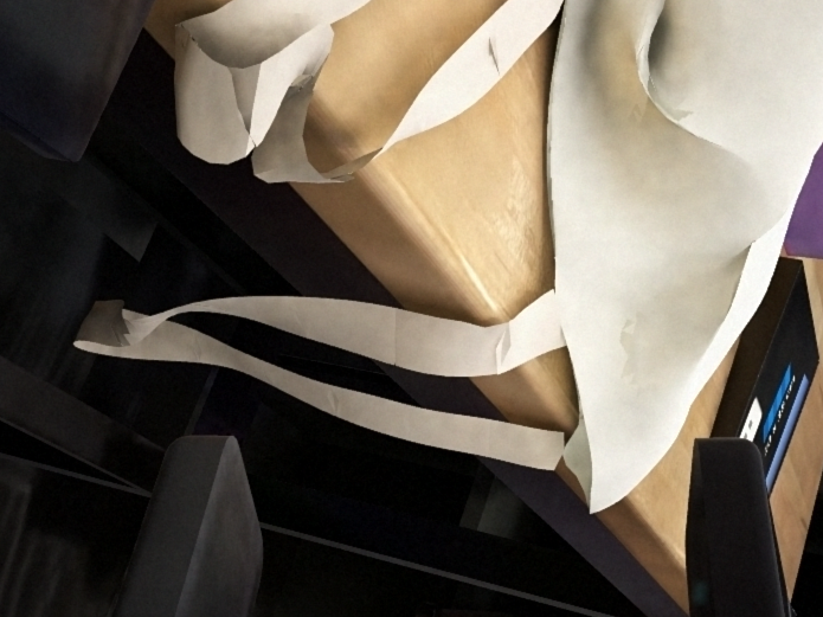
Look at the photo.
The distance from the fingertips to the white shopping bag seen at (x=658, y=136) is 0.330m.
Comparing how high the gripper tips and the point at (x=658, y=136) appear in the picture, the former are lower.
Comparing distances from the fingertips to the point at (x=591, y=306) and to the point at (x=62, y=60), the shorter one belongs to the point at (x=62, y=60).
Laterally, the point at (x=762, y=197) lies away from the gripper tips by 0.081m to the right.
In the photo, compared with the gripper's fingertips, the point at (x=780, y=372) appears higher.
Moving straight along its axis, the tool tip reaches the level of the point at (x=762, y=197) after 0.291m.
